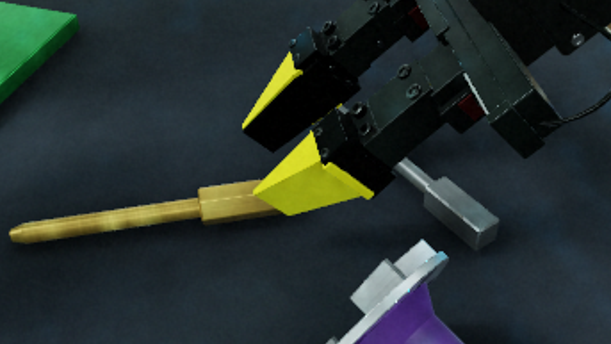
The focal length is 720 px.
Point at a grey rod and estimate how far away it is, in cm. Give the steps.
Location: (446, 193)
Opposite edges: (433, 215), (458, 187)
Span in the image = √((458 − 433)² + (215 − 187)²) = 38 px
Physical span ≈ 1.6 cm
Distance from the camera = focal length × physical span / span in the image = 720 × 1.6 / 38 = 30.3 cm
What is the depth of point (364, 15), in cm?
27.6
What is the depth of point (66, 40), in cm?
37.7
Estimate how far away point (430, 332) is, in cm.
20.1
